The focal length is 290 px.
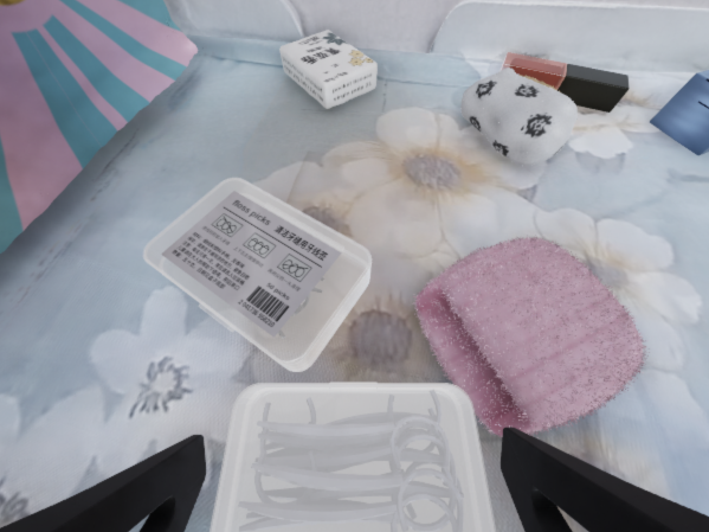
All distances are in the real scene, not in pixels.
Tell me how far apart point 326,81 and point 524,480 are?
219 millimetres

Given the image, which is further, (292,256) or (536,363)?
(292,256)

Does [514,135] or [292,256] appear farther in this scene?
[514,135]

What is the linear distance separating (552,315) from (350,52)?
0.212 metres

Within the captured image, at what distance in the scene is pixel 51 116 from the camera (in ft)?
0.480

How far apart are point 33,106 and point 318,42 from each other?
0.173m

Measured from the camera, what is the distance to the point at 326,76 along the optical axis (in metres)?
0.191

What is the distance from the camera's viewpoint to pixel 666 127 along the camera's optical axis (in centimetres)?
18.7

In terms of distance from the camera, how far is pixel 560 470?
63 millimetres

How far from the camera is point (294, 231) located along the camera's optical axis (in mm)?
130

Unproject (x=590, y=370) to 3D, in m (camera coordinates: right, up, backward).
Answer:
(0.080, -0.035, -0.098)

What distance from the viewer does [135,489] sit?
0.062 metres

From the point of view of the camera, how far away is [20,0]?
127mm

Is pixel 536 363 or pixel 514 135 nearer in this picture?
pixel 536 363

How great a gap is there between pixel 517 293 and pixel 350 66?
0.599 feet

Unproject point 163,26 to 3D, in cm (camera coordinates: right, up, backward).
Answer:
(-13.2, 16.7, -19.8)

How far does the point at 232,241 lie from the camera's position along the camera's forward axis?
0.127 meters
